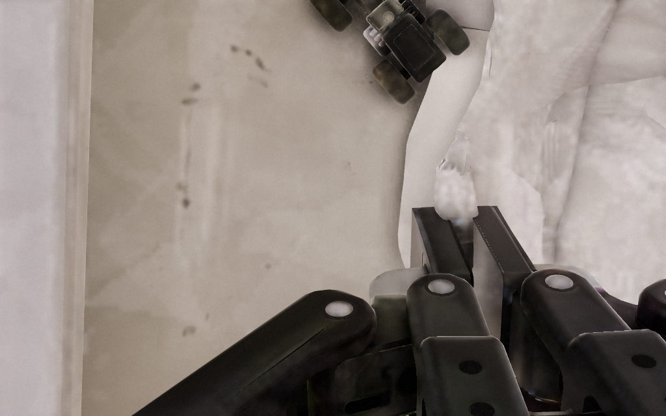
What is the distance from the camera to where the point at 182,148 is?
0.21 metres

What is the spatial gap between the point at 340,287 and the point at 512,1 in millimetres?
98

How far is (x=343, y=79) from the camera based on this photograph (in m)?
0.20

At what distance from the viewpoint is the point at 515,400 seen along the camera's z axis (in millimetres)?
89

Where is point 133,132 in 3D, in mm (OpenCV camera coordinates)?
(-57, -22, 205)

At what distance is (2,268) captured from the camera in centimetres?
13.8

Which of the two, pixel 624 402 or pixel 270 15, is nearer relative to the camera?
pixel 624 402

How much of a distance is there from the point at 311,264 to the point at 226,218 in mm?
29

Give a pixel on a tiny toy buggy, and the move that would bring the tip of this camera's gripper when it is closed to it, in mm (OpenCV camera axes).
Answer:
(397, 36), offset (-11, -53, 16)

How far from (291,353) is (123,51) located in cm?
12.2

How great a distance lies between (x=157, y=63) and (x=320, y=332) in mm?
114

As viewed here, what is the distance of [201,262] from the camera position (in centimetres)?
21.8

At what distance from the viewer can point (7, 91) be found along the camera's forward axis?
5.02 inches

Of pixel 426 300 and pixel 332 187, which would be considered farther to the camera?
pixel 332 187

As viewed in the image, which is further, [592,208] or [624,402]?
[592,208]

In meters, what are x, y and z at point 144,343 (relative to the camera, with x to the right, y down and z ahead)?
(-0.059, 0.042, 0.226)

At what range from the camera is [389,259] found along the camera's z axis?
220 mm

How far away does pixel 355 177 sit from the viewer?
0.21 m
